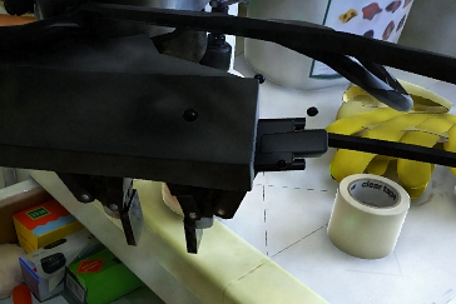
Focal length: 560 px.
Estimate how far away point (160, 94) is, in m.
0.20
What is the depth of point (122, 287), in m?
0.68
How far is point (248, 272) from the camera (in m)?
0.44
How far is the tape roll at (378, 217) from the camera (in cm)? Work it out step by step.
True span ≈ 7.2 cm
Opposite edges: (353, 256), (380, 176)
Span in the image = √((380 − 353)² + (256 − 176)²) = 84 px
Distance = focal length × true span / span in the image = 560 × 7.2 / 84 = 48.0 cm
